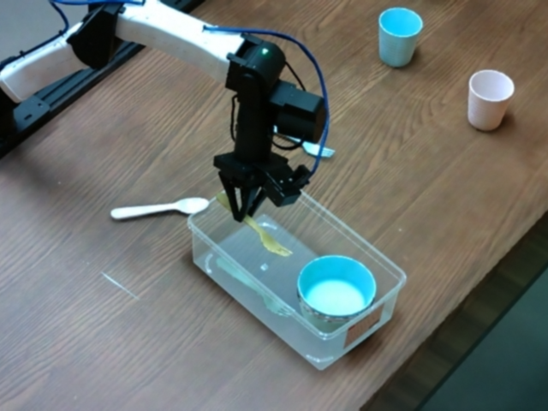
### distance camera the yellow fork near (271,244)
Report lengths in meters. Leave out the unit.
2.45

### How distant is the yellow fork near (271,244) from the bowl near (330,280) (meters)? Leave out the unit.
0.14

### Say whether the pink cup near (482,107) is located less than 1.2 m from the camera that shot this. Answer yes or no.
No

